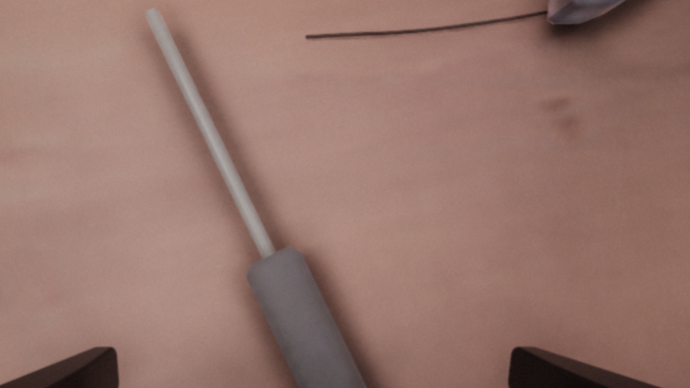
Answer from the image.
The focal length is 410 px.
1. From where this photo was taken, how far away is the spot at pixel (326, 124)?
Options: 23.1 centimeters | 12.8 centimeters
12.8 centimeters
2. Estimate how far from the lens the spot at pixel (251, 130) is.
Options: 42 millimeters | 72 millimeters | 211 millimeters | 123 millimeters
123 millimeters
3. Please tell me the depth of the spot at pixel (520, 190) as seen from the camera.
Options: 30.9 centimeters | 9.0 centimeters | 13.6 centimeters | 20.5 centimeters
13.6 centimeters
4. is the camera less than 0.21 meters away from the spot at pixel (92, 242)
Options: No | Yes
Yes
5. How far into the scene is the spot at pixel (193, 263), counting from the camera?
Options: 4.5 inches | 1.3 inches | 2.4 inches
4.5 inches
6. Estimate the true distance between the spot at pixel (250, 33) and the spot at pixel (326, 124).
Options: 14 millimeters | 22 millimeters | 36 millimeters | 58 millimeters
36 millimeters
